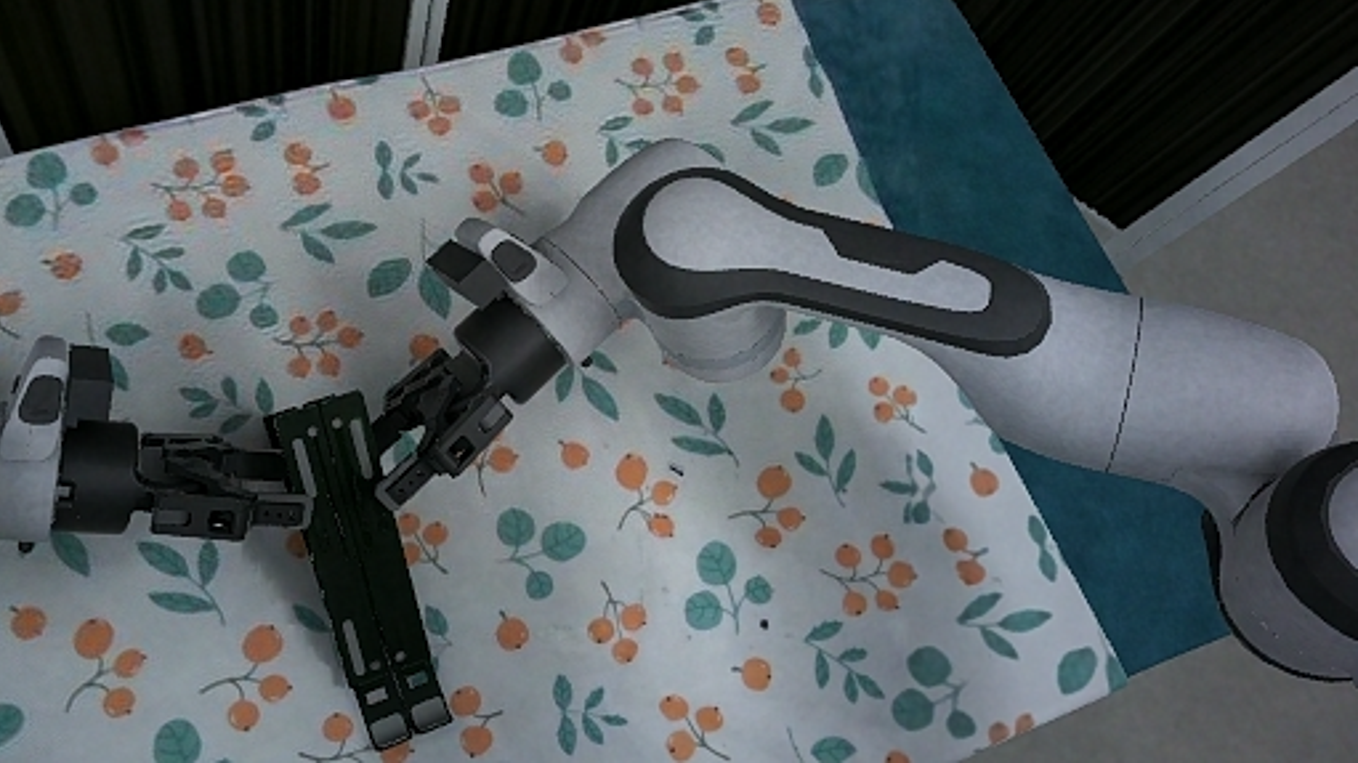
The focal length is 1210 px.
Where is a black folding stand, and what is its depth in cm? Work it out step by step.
Pixel: (338, 466)
Endpoints: (319, 584), (406, 556)
Apparent span = √((406 - 319)² + (584 - 556)²) = 91 px
True span ≈ 6.5 cm
Depth = focal length × true span / apparent span = 1210 × 6.5 / 91 = 86.4 cm
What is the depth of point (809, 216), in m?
0.740
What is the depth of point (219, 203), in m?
1.044
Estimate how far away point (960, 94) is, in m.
1.214
